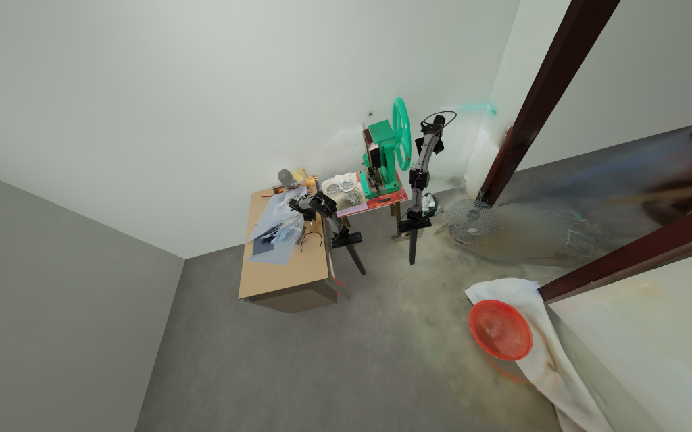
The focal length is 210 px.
Q: Which of these is closer to the viewer: the green hand press at <389, 138> or the red plastic basin at <485, 324>?
A: the green hand press
Q: How much distance separates the camera from the large translucent bag at <277, 217>?
A: 1.60 m
Q: distance from the green hand press at <389, 138> to the large translucent bag at <277, 217>?
A: 0.96 m
Q: What is the direct line distance between the red plastic basin at <485, 324> and the spot at pixel <287, 208>?
A: 1.70 m
Q: 1 m — is the spot at pixel <343, 175> closer than that to the camera?
A: no
Q: Say the depth of the spot at pixel <572, 394>.
A: 1.31 m
Q: What distance separates the spot at pixel <378, 153> from the camera?
A: 1.29 m
Q: Does the spot at pixel <525, 349> appear deeper in the image than the spot at pixel <330, 214>?
A: yes
